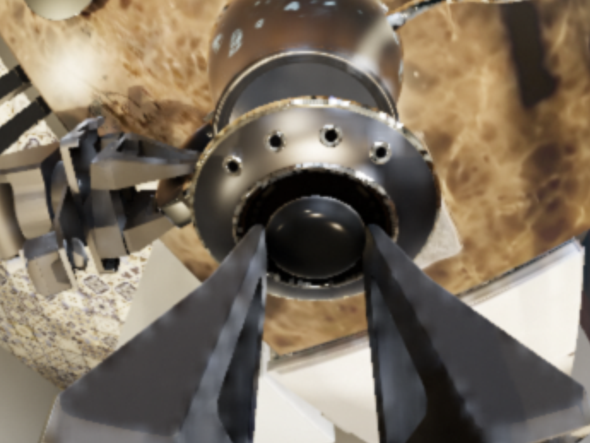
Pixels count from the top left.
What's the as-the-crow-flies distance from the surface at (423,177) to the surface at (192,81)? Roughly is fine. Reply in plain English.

Roughly 11 in.

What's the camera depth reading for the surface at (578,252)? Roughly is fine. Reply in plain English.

Somewhere near 27 in.

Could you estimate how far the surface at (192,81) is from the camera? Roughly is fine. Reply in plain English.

13 in or so.

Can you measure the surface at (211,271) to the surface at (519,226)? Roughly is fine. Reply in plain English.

Around 16 in, point to point.

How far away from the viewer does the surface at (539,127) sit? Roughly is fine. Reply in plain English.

That's 14 in.

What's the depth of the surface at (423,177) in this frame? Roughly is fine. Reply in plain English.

About 4 in.

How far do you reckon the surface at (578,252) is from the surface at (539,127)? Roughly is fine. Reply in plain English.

My estimate is 21 in.

